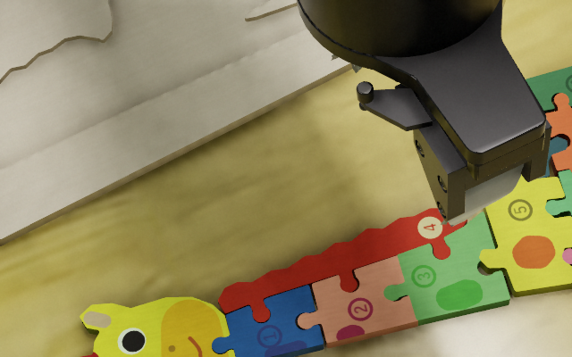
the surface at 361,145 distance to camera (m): 0.632
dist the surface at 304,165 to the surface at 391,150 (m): 0.039
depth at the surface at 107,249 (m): 0.616
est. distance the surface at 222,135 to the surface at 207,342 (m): 0.101
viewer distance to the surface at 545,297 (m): 0.594
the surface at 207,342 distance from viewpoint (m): 0.587
